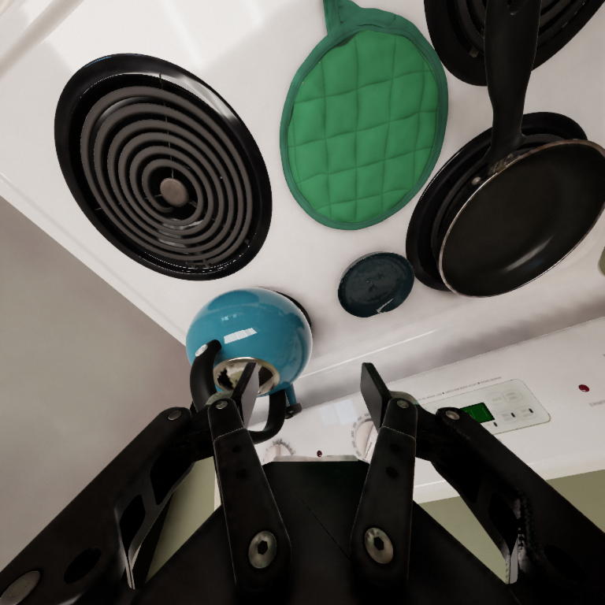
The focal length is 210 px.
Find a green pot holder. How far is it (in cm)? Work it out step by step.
Location: (386, 125)
Opposite edges: (286, 95), (441, 147)
Span in pixels = sqrt((441 - 286)**2 + (147 - 95)**2) = 163 px
True span ~ 19.0 cm
Distance from the camera = focal length * true span / span in pixels = 210 * 19.0 / 163 = 24.5 cm
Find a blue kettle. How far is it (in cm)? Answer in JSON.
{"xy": [250, 317], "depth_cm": 27.6}
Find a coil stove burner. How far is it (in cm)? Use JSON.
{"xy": [174, 99], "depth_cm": 21.3}
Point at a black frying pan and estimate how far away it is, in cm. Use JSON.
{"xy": [506, 203], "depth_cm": 28.9}
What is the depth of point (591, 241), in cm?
34.7
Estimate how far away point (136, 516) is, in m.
0.069
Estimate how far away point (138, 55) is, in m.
0.199
